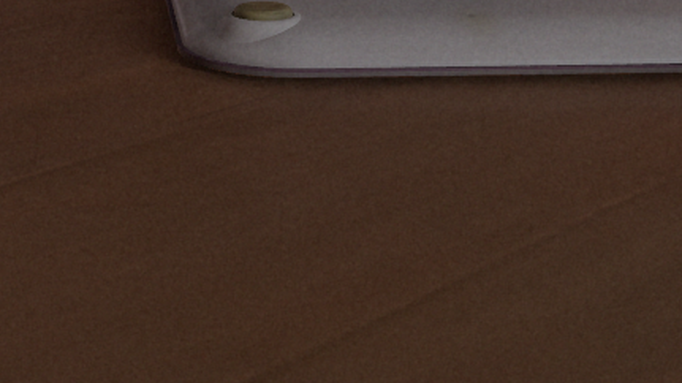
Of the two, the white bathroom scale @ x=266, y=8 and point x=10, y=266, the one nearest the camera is point x=10, y=266.
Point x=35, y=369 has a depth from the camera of 18.4 inches.
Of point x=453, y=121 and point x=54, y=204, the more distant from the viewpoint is point x=453, y=121.
